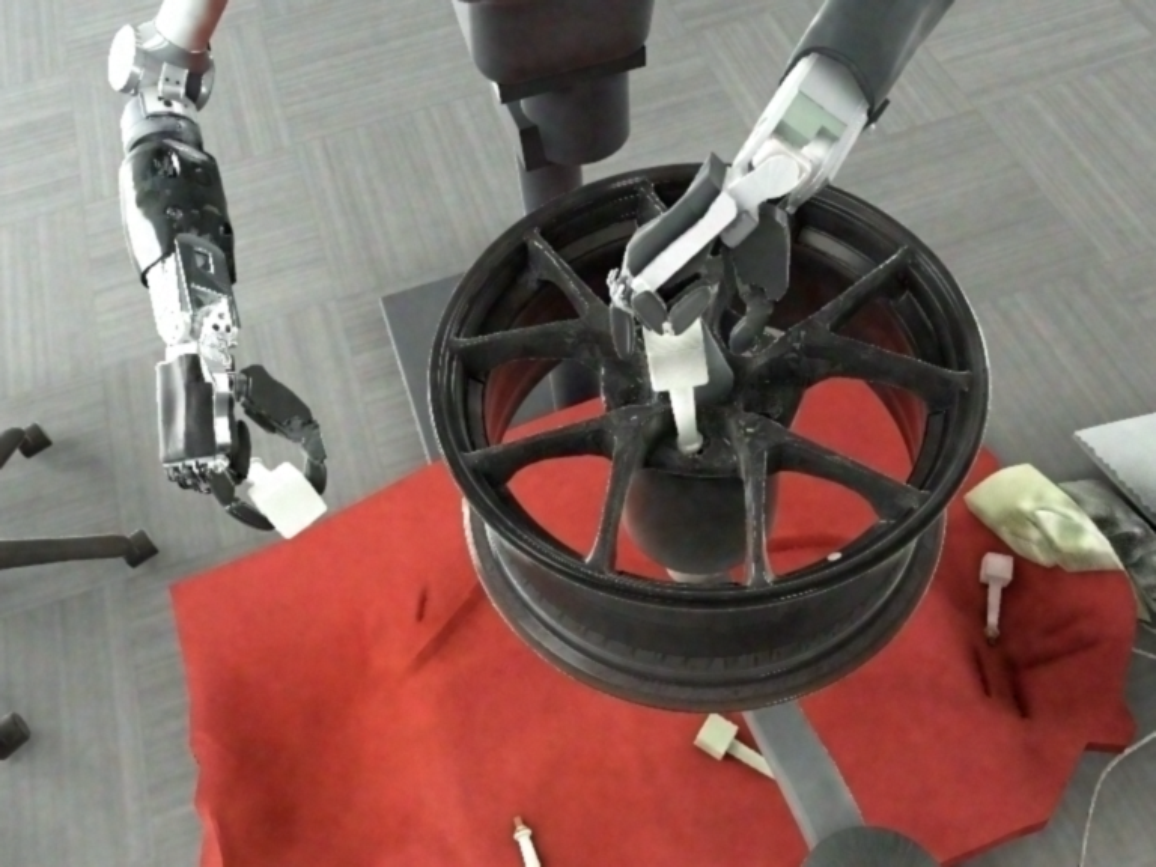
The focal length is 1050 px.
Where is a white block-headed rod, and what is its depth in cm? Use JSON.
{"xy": [995, 578], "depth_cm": 174.1}
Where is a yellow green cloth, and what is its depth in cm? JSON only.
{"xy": [1018, 492], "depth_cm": 168.3}
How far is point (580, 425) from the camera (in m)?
0.82
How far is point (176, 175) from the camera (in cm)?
91.2
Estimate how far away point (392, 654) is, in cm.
159.5
